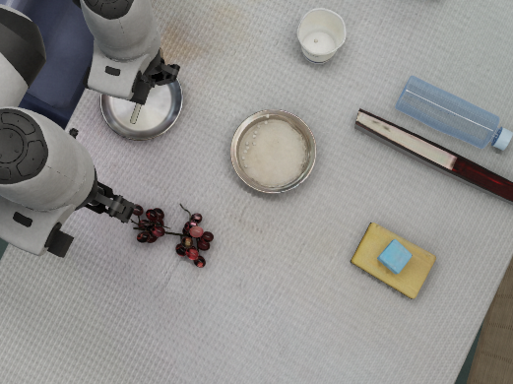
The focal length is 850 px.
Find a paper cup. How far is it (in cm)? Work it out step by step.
Pixel: (308, 30)
Edges: (303, 54), (336, 13)
Size in pixels = √((336 - 303)² + (54 - 13)²) = 53 px
True size ≈ 8.6 cm
Depth = focal length × true size / size in pixels = 850 × 8.6 / 53 = 137.9 cm
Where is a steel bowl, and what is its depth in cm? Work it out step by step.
Pixel: (235, 149)
Edges: (230, 151), (317, 151)
Size in pixels = 317 - 230 = 87 px
True size ≈ 13.5 cm
Depth = focal length × true size / size in pixels = 850 × 13.5 / 87 = 131.9 cm
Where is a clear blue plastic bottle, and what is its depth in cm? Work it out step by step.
Pixel: (415, 96)
Edges: (402, 91), (498, 137)
Size in pixels = √((498 - 402)² + (137 - 91)²) = 106 px
True size ≈ 16.1 cm
Depth = focal length × true size / size in pixels = 850 × 16.1 / 106 = 129.1 cm
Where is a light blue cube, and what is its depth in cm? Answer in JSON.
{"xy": [397, 256], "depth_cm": 126.8}
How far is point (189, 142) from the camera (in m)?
1.403
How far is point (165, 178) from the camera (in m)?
1.397
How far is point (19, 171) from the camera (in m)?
0.770
